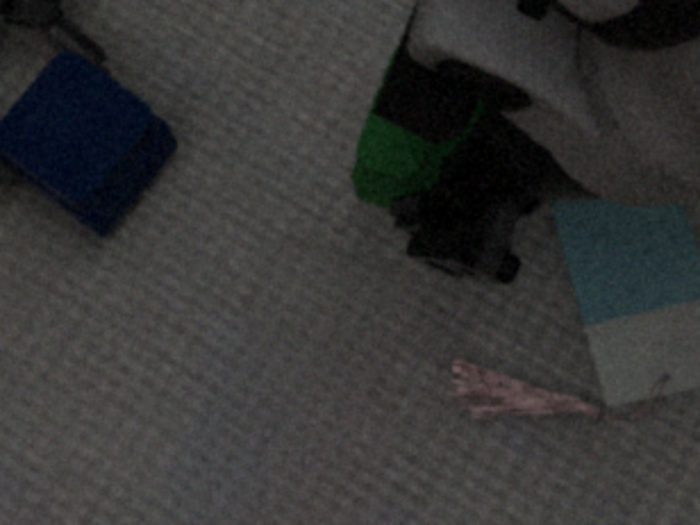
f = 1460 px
Taking depth into account, point (505, 260) and the blue block at pixel (96, 142) are 24.7 cm apart.
Taking depth into account, point (673, 321) and point (626, 403) are 4.9 cm apart.
Taking depth into account, point (405, 403) and point (255, 453) are 7.9 cm apart.
Taking depth into account, point (605, 39) and point (246, 98) are 40.1 cm apart.
